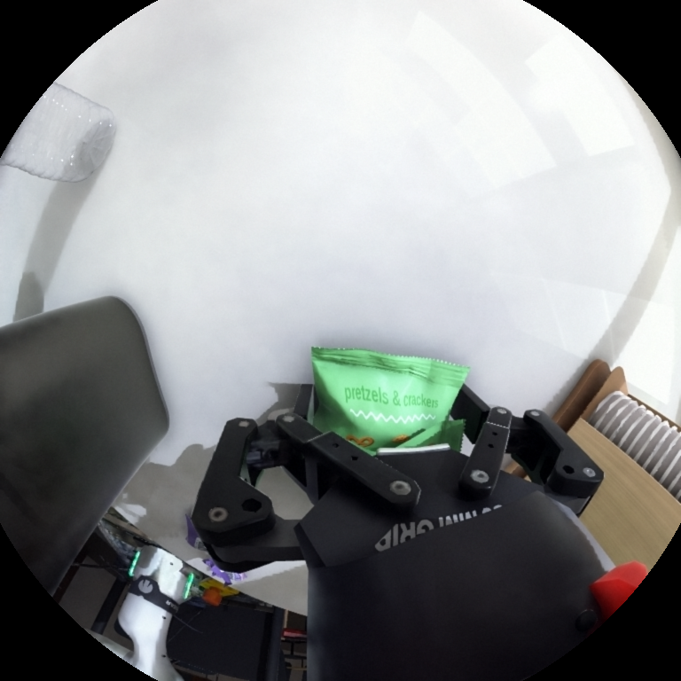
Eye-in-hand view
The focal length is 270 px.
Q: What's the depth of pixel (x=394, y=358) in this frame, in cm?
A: The depth is 12.9 cm.
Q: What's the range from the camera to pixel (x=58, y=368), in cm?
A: About 7.1 cm.
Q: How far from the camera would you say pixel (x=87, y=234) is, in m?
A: Somewhere near 0.122 m.
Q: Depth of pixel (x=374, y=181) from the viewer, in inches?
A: Roughly 5.0 in.
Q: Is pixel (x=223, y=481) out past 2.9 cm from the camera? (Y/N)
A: Y
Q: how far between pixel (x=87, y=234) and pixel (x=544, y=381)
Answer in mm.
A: It's about 368 mm.
